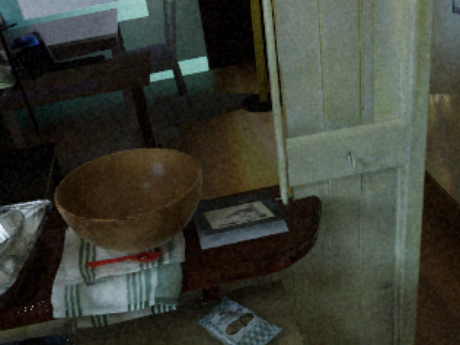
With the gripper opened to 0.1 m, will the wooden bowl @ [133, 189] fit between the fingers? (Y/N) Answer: N
